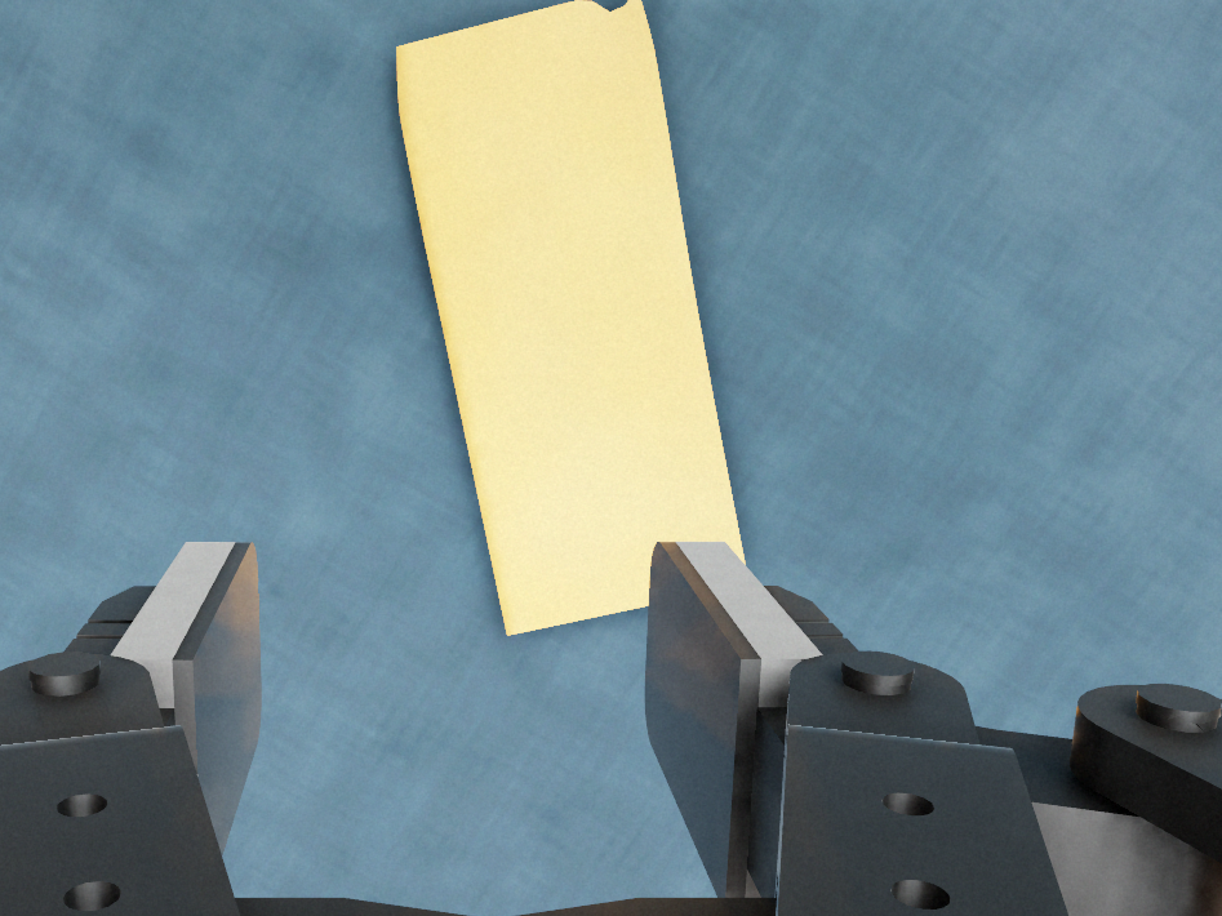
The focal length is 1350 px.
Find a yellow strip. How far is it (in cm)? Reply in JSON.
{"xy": [532, 130], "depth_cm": 22.6}
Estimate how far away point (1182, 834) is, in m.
0.084
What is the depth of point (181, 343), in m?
0.238
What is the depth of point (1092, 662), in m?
0.244
